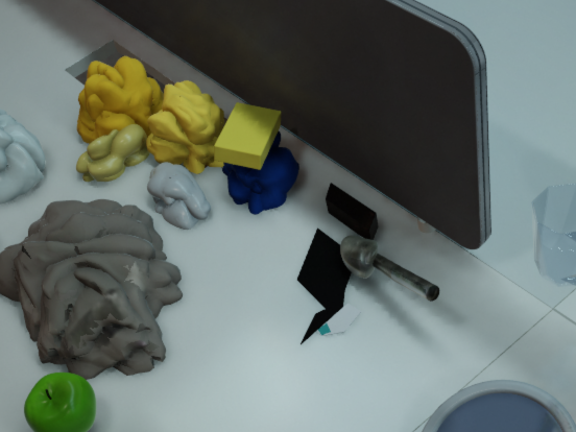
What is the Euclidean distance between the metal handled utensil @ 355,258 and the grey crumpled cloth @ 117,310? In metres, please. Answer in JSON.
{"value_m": 0.29}

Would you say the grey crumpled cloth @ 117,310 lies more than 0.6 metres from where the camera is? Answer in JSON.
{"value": true}

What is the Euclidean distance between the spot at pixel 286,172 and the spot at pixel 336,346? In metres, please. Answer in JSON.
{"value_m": 0.27}

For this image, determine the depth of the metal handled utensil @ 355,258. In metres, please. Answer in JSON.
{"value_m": 1.25}

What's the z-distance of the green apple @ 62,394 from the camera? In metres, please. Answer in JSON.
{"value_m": 1.14}

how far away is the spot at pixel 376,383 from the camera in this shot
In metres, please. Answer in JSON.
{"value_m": 1.16}

